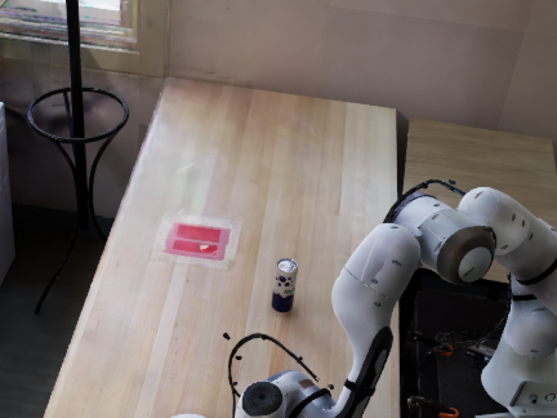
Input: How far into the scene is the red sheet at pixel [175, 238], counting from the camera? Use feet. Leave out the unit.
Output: 8.2
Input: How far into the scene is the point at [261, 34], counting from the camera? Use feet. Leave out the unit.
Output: 9.9
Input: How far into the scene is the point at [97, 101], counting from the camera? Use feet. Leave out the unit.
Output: 10.6
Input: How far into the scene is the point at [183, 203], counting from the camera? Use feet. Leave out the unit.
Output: 8.6
